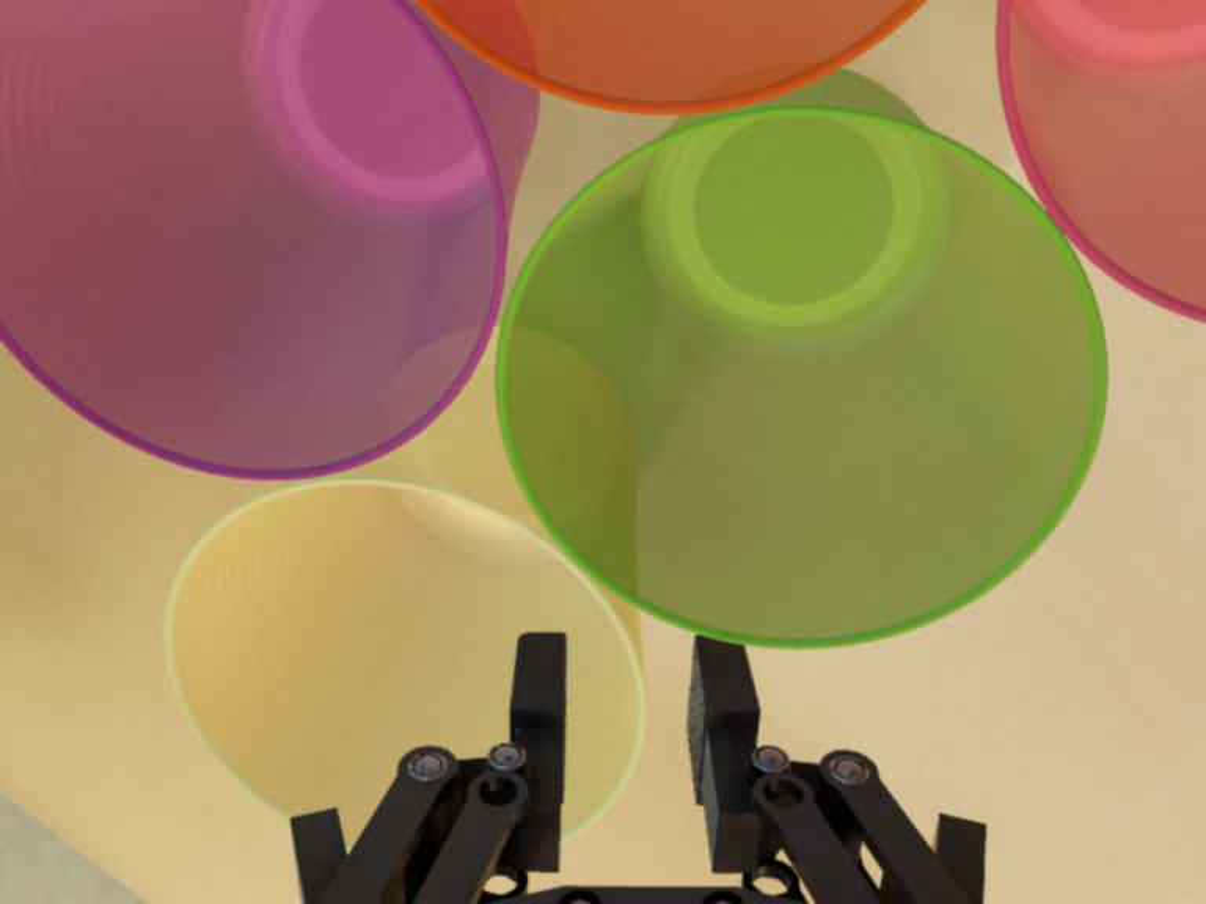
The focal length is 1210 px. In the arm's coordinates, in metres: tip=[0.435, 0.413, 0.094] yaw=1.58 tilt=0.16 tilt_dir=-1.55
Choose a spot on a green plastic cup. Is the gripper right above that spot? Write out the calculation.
Green plastic cup: pixel (721, 503)
Spot straight below the gripper: (639, 626)
Offset right in the picture ≈ 0.012 m
Offset up in the picture ≈ 0.021 m
Picture right, in the arm's axes = (cos(yaw), sin(yaw)) = (cos(1.58), sin(1.58)) = (-0.009, 1.000)
Picture up, in the arm's axes = (-sin(yaw), cos(yaw)) = (-1.000, -0.009)
Move = offset right × picture right + offset up × picture up = 0.012 × (-0.009, 1.000) + 0.021 × (-1.000, -0.009) = (-0.021, 0.012) m
New position = tip + move = (0.435, 0.413) + (-0.021, 0.012) = (0.414, 0.425) m
Length of the move = √((-0.021)² + 0.012²) = 0.024 m
Lined up (within 0.02 m)? 0.024 ≥ 0.02, so no
